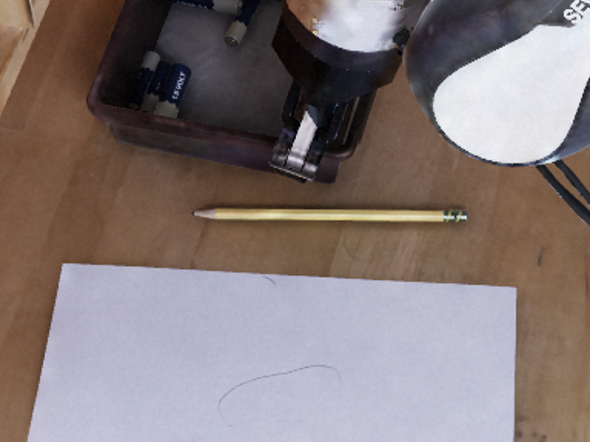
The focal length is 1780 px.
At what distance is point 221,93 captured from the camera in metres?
1.179

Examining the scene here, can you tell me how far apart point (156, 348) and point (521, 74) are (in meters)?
0.373

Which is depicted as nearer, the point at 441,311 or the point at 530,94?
the point at 530,94

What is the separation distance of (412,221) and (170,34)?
0.219 metres

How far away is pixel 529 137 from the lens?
80.3cm

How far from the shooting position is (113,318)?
3.560 feet

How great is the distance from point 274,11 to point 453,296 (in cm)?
25.6

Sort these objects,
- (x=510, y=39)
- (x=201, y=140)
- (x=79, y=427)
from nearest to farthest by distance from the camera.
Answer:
(x=510, y=39) < (x=79, y=427) < (x=201, y=140)

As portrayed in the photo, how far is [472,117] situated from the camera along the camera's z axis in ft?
2.632

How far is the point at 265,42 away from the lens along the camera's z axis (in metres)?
1.203

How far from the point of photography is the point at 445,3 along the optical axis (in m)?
0.801

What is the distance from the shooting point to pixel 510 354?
1.062 m

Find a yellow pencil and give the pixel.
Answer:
(248,214)

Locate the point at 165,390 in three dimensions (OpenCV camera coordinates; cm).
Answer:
(-7.5, 9.9, 105.8)

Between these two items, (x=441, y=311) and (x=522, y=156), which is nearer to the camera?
(x=522, y=156)

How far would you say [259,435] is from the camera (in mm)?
1039

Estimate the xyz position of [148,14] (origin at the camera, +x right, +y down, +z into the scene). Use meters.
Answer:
(-0.096, -0.136, 1.186)

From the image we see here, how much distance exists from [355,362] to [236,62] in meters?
0.243
